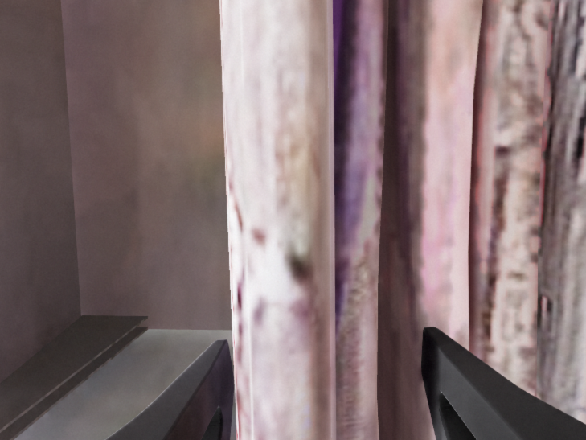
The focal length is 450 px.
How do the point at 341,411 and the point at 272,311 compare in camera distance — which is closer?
the point at 272,311

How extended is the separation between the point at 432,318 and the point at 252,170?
0.099m

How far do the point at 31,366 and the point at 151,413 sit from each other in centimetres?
43.0

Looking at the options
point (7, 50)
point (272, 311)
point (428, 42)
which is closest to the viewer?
point (272, 311)

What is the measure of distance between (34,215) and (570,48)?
1.506 ft

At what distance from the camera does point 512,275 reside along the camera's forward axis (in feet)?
0.465

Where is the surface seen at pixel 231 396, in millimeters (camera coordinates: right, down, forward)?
(-14, 42, 110)

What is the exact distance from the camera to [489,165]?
5.41 inches

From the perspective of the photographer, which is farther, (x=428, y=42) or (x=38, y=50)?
(x=38, y=50)

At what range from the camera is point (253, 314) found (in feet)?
0.243

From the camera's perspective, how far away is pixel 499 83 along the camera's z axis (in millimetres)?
131

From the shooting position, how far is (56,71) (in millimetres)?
465

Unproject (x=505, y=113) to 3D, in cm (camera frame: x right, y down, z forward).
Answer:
(6.5, -3.3, 13.3)

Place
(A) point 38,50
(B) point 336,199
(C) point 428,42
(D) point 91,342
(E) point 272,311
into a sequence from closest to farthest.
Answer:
(E) point 272,311 < (C) point 428,42 < (B) point 336,199 < (A) point 38,50 < (D) point 91,342

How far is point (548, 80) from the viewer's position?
0.129 meters

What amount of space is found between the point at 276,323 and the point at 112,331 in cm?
47.8

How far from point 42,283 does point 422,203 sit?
1.443 feet

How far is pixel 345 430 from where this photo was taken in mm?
148

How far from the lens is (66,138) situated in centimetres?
49.0

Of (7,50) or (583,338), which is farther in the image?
(7,50)

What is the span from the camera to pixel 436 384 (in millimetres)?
98

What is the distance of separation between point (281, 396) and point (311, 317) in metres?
0.016

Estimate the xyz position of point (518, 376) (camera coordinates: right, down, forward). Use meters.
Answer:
(0.074, 0.051, 0.147)
